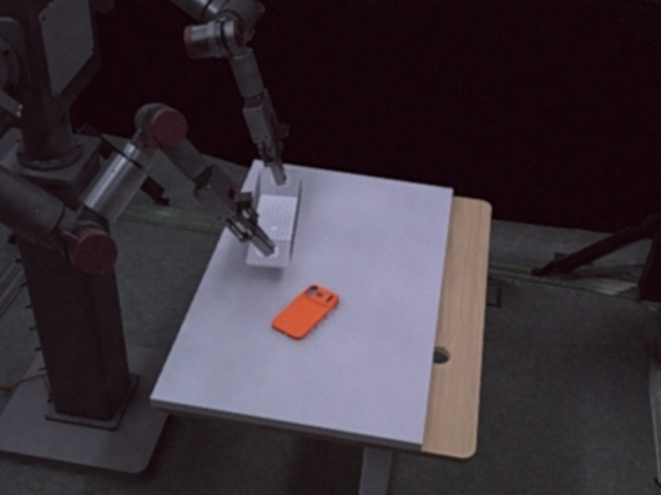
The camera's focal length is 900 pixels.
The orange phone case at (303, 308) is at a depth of 183 cm.
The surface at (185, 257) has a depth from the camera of 297 cm.
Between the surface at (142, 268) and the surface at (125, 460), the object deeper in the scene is the surface at (142, 268).
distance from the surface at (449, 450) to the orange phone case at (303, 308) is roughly 42 cm
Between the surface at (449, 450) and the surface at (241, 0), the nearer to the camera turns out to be the surface at (449, 450).
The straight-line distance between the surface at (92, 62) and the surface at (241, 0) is 34 cm.
